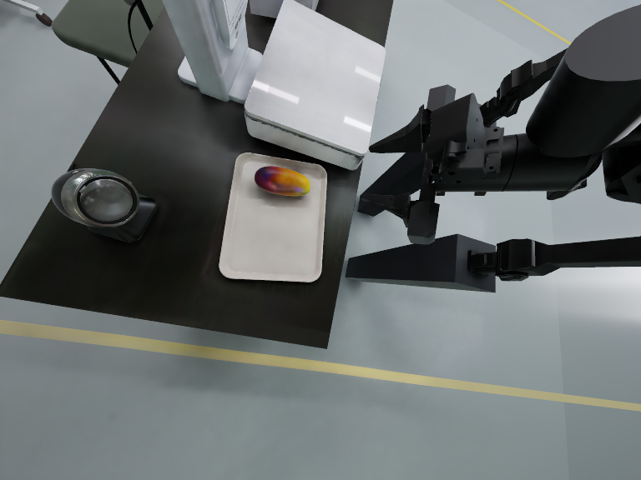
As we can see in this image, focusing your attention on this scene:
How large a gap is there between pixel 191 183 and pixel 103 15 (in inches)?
44.31

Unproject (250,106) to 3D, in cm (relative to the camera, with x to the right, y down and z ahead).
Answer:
(-15.2, -29.1, 41.1)

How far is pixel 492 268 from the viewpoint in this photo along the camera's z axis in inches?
18.91

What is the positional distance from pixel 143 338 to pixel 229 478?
863mm

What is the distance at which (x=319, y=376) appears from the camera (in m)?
1.178

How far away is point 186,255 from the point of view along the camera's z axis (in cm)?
41.6

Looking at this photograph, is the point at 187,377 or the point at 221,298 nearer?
the point at 221,298

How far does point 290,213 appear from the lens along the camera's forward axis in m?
0.483

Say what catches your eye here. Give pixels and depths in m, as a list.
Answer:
- white scale (336, 84): 0.475 m
- mango (288, 186): 0.441 m
- black barcode scanner (88, 191): 0.288 m

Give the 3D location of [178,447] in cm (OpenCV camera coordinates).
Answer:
(-72.9, 106.3, 96.9)

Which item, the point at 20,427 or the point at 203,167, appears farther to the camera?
the point at 20,427

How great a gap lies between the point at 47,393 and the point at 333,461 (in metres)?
1.504

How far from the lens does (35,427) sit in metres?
0.869

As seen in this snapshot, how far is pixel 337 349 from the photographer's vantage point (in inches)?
48.44

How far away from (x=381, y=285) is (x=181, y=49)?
145.7 centimetres

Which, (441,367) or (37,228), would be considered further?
(441,367)

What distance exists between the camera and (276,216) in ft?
1.554

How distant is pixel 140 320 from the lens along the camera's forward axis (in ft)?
3.363
